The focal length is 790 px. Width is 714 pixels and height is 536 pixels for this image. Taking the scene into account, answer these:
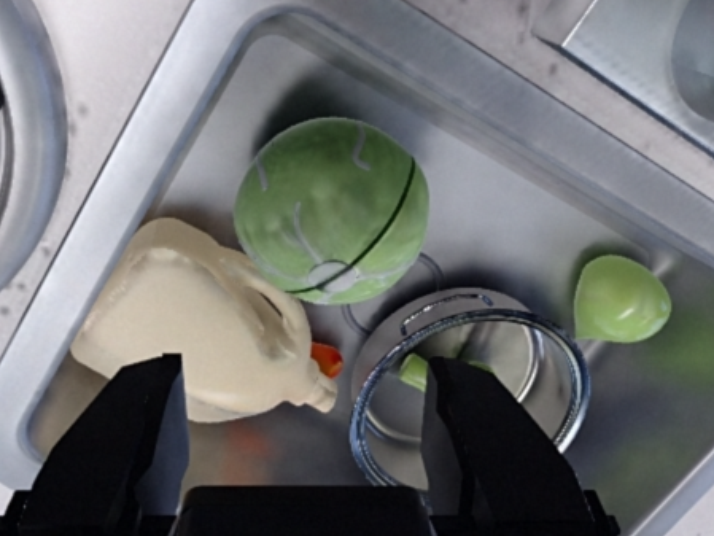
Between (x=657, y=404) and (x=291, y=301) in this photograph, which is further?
(x=657, y=404)

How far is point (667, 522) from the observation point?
322 mm

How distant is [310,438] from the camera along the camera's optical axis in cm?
33.3

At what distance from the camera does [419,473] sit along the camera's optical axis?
34.9cm

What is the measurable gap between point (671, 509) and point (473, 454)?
0.22m

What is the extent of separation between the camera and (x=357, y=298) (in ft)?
0.85

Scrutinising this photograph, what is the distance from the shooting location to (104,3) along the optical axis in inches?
7.27

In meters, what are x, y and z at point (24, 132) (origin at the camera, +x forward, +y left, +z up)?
(0.183, 0.080, 0.032)

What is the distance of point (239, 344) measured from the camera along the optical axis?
274 mm

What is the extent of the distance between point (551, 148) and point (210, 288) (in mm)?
119

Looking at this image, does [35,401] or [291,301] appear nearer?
[35,401]

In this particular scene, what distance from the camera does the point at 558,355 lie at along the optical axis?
0.33 m

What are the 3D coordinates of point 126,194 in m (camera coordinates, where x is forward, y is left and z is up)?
(0.206, 0.062, 0.020)

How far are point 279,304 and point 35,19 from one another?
134 millimetres

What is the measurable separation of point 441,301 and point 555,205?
69 millimetres

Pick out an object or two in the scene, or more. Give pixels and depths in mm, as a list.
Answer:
- green cabbage (334, 178): 234 mm

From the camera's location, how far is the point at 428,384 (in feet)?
0.52
